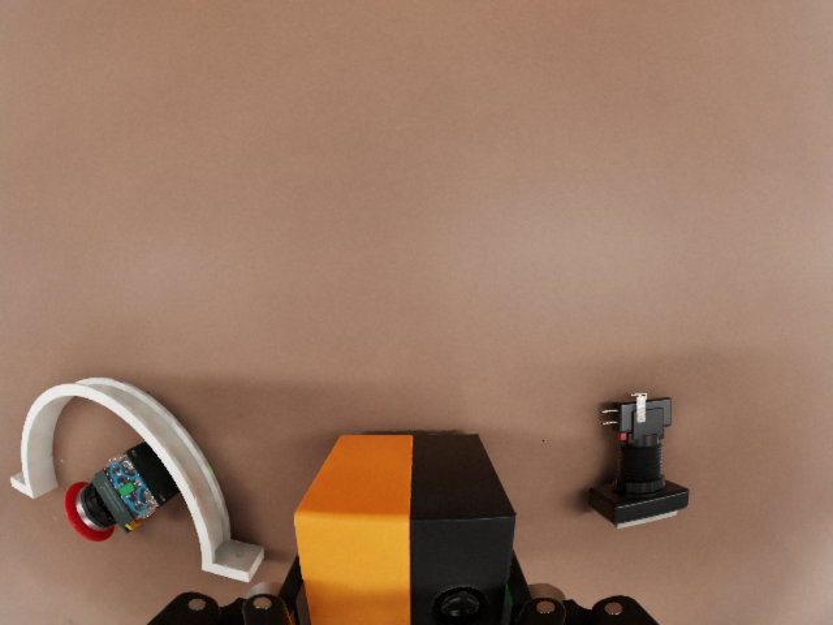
Input: How far above or below the gripper's pointing line is the black push switch in the wrist camera image?
Output: up by 0.6 cm
Input: The black push switch sideways from the fingers: how far?
Output: right by 11.1 cm
Input: Which do the jaws come closer to, the red push button located at (141, 495) or the white pipe clamp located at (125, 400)?
Output: the red push button
